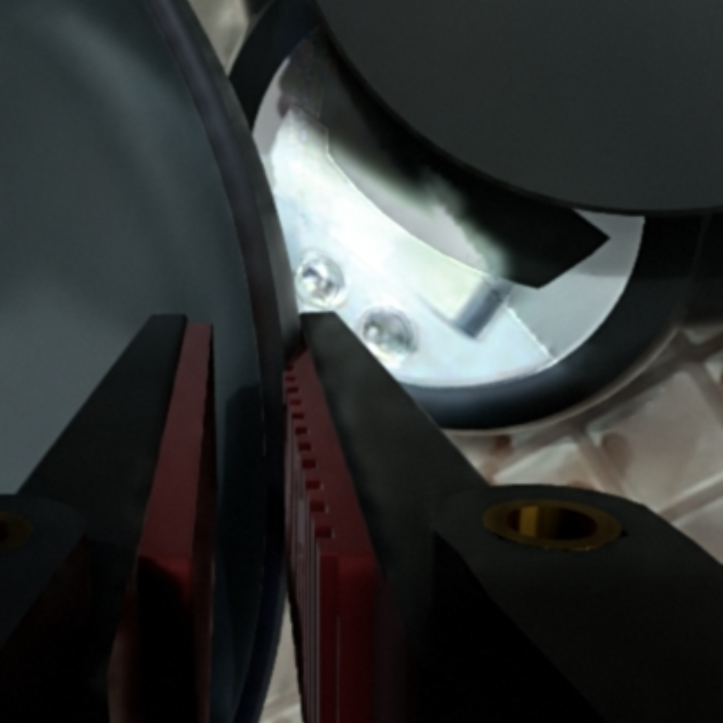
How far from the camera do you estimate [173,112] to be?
14.1cm

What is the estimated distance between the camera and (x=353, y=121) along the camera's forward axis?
0.19 m

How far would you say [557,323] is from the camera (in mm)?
187

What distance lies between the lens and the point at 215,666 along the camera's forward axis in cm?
13.9

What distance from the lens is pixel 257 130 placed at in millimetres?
196

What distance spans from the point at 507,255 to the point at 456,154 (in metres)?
0.03

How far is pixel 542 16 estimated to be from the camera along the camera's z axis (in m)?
0.16

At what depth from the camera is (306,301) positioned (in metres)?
0.20

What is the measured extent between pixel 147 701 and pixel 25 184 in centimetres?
11.9

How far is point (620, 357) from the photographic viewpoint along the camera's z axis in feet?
0.61

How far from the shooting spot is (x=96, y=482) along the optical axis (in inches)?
2.59

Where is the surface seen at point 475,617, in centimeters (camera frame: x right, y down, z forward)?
(0.5, 1.0, 4.2)

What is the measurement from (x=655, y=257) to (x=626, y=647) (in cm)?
14.8

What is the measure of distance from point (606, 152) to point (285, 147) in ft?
0.20

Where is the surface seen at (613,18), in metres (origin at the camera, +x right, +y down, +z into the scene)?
(0.035, -0.048, 0.156)

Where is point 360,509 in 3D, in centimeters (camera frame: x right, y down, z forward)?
(0.0, 0.9, 6.5)
